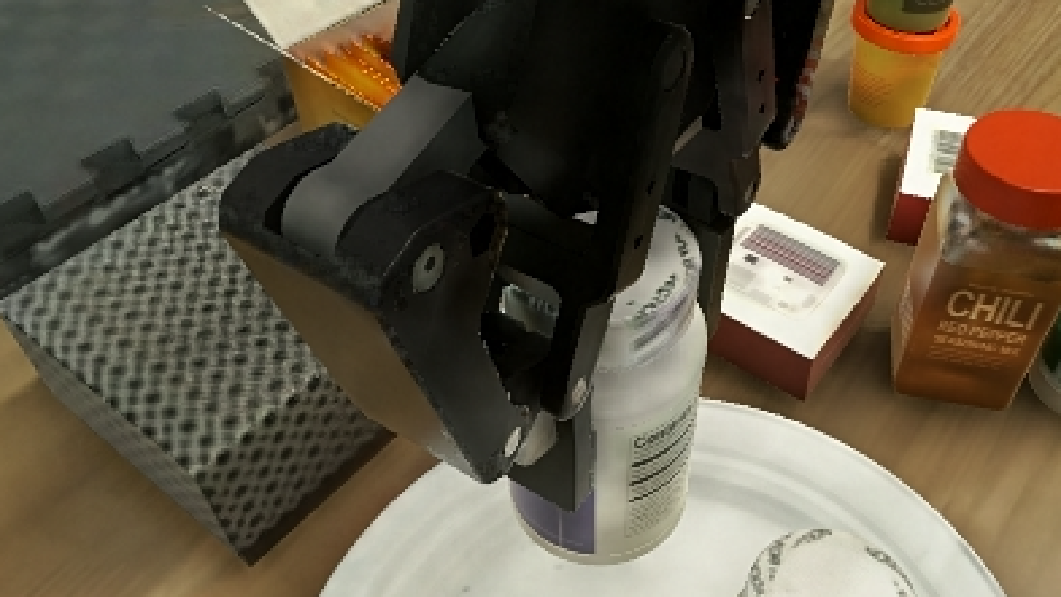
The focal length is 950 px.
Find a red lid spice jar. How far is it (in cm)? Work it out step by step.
Pixel: (997, 328)
Opposite edges: (907, 273), (1049, 327)
Apparent span = sqrt((1049 - 907)^2 + (327 - 273)^2) = 152 px
Actual span: about 5.4 cm
Distance = focal length * actual span / apparent span = 950 * 5.4 / 152 = 33.8 cm
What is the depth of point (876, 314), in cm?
39.5
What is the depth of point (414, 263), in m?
0.105
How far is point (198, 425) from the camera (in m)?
0.282
